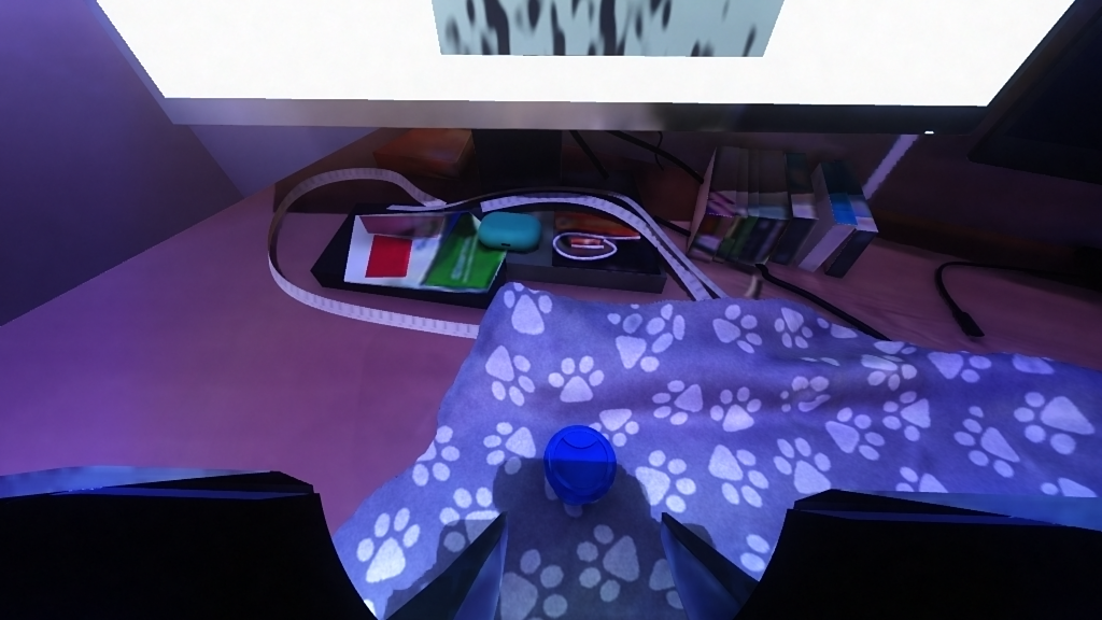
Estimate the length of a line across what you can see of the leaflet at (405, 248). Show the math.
Actual size ≈ 15.6 cm
Edges: (349, 245), (506, 254)
Apparent size = √((506 - 349)² + (254 - 245)²) = 157 px
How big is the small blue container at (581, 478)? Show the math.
Actual size ≈ 3.8 cm
Edges: (546, 477), (613, 450)
Apparent size = √((613 - 546)² + (477 - 450)²) = 72 px
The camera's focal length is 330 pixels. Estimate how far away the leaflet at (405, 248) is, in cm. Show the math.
Depth = focal length · actual size / apparent size = 330 · 15.6 / 157 = 32.8 cm
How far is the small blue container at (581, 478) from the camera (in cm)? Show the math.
Depth = focal length · actual size / apparent size = 330 · 3.8 / 72 = 17.4 cm
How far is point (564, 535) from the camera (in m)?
0.19
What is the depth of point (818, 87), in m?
0.23
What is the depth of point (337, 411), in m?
0.24
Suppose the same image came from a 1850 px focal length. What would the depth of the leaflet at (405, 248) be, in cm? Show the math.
Depth = focal length · actual size / apparent size = 1850 · 15.6 / 157 = 183.8 cm
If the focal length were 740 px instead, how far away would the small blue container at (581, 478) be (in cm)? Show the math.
Depth = focal length · actual size / apparent size = 740 · 3.8 / 72 = 39.1 cm
